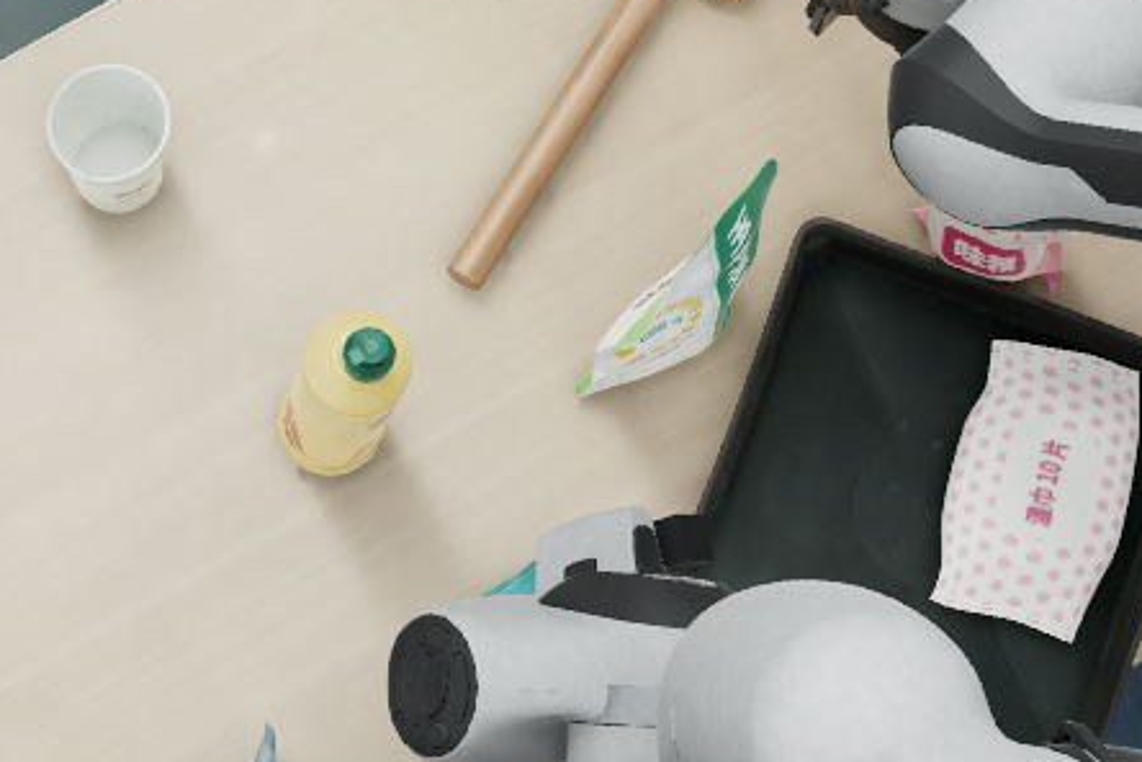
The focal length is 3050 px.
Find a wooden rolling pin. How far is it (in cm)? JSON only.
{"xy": [631, 21], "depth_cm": 193.2}
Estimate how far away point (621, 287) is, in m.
1.927
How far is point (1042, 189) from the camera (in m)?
1.325
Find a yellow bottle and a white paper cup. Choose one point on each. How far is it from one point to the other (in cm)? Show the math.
Yellow bottle: pixel (351, 423), depth ≈ 174.9 cm
White paper cup: pixel (109, 142), depth ≈ 193.7 cm
Difference across the image ≈ 23.9 cm
Depth difference = 193.7 − 174.9 = 18.8 cm
Distance = √(difference across the image² + depth difference²) = √(23.9² + 18.8²) = 30.4 cm
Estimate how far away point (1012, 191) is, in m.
1.338
